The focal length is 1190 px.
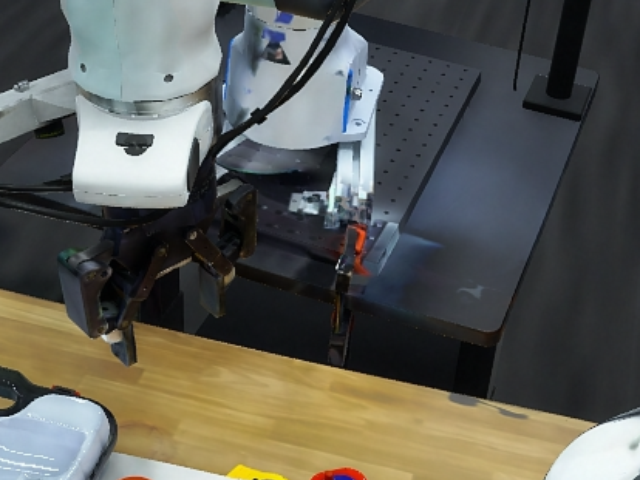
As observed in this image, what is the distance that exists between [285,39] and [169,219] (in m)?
0.547

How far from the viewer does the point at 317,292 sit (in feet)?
4.103

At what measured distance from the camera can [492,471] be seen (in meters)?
1.138

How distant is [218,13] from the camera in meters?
1.708

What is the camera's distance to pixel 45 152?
1395 mm

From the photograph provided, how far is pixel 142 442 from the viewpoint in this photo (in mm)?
1145

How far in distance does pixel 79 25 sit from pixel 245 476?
1.769ft

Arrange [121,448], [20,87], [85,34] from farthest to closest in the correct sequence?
[121,448]
[20,87]
[85,34]

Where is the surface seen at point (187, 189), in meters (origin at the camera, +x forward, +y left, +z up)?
(0.673, 0.074, 0.029)

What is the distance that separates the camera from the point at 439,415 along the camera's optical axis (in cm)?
119.4

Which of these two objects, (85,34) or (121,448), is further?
(121,448)

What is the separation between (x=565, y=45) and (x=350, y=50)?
340 mm

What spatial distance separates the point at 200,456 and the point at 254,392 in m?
0.099

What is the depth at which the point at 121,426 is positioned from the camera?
115.9cm

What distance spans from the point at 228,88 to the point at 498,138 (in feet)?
1.187

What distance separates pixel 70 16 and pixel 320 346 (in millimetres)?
1324

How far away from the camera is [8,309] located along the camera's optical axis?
4.221 feet

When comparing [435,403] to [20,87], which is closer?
[20,87]

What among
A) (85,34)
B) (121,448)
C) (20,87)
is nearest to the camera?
(85,34)

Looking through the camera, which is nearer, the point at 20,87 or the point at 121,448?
the point at 20,87

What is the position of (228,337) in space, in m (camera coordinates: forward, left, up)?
(1.945, 0.149, -0.158)

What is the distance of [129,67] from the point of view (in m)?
0.662

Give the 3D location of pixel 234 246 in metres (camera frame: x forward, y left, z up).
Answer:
(0.839, 0.060, -0.004)
